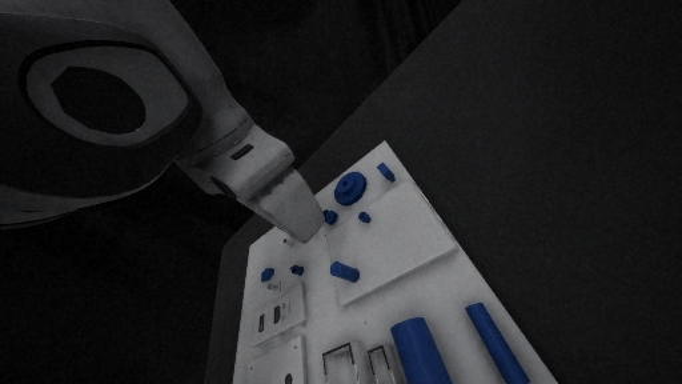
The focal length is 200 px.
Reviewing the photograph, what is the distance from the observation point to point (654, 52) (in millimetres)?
189

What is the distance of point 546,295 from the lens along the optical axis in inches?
6.29

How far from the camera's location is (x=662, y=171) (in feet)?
0.502

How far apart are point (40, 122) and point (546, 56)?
0.437 metres

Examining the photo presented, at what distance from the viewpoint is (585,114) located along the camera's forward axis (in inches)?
7.86

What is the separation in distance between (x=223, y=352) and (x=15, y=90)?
0.445 m

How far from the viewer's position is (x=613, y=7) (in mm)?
231

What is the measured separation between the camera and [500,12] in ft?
1.112

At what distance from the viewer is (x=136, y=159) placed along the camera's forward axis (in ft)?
0.378

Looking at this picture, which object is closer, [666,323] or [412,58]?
[666,323]

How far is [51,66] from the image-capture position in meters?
0.090

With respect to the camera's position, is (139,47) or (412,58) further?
(412,58)

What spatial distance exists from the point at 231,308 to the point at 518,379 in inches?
18.07

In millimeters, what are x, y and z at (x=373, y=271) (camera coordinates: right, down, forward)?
(38, 92, 239)

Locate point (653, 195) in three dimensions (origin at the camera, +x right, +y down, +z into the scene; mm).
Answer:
(229, 2, 150)

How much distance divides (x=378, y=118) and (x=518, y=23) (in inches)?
9.40

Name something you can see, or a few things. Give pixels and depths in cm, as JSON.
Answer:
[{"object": "blue round gear", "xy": [352, 186], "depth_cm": 32.8}, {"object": "large blue cylinder", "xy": [409, 346], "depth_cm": 16.6}, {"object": "thin blue rod", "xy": [496, 338], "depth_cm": 15.2}]

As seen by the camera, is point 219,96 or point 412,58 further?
point 412,58
